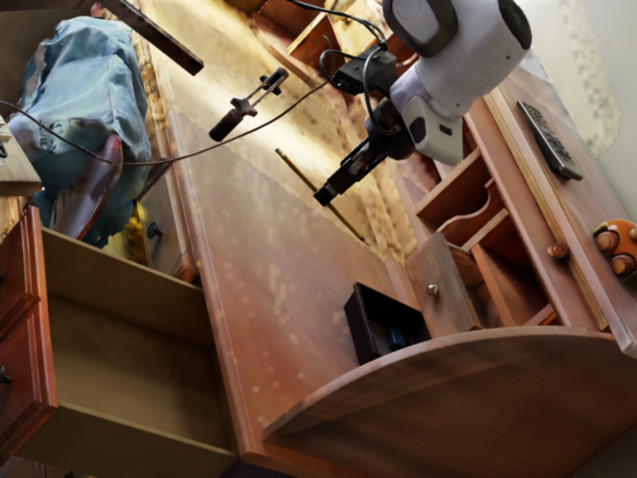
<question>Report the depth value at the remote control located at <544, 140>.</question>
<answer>Roughly 1.98 m</answer>
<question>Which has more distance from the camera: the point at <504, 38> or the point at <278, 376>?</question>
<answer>The point at <278, 376></answer>
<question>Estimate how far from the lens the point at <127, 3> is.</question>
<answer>Roughly 1.75 m</answer>
